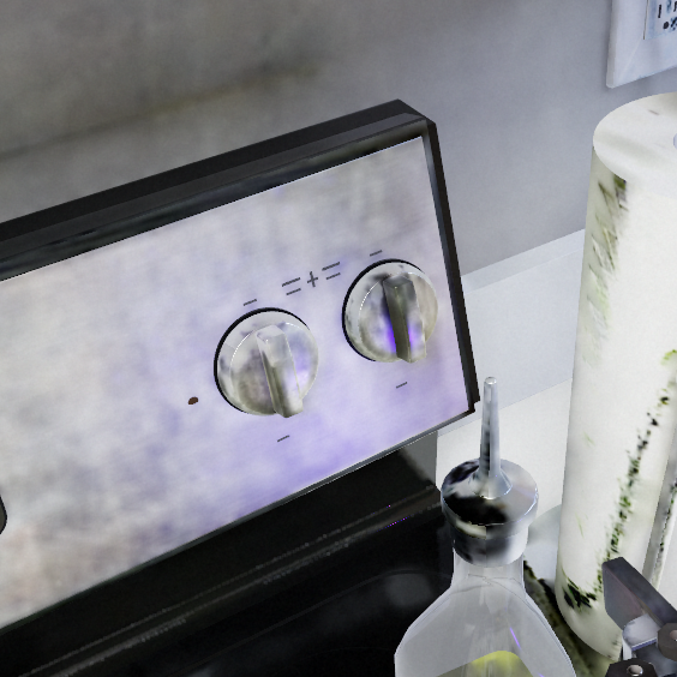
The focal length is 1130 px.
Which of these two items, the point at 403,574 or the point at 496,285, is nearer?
the point at 403,574

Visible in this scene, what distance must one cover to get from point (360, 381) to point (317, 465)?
47 millimetres

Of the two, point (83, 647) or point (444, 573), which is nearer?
point (83, 647)

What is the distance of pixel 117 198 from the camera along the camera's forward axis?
0.515 meters

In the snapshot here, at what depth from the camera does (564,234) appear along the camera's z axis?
2.543 ft

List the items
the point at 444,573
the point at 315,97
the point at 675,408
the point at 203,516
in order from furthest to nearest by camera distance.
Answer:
the point at 444,573, the point at 315,97, the point at 203,516, the point at 675,408

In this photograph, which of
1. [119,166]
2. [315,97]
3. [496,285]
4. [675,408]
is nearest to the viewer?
[675,408]

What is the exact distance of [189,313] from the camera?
509 mm

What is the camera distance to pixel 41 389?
0.484m

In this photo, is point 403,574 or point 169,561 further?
point 403,574

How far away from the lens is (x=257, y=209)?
51.2 centimetres

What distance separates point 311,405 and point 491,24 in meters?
0.258

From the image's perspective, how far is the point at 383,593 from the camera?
2.190ft

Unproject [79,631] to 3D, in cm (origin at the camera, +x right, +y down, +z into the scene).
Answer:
(-14.2, 16.1, 62.0)

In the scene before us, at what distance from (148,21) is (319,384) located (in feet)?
0.645

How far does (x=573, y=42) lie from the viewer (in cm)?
69.1

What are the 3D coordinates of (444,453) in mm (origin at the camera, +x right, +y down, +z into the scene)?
(72, 78, 763)

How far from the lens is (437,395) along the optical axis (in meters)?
0.593

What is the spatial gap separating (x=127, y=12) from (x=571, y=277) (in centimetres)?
35.9

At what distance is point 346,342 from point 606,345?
0.128 metres

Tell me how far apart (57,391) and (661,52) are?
0.456 metres

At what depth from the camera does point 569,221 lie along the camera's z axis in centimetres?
77.1

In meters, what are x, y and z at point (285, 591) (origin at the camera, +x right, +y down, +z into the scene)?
(-0.032, 0.151, 0.674)
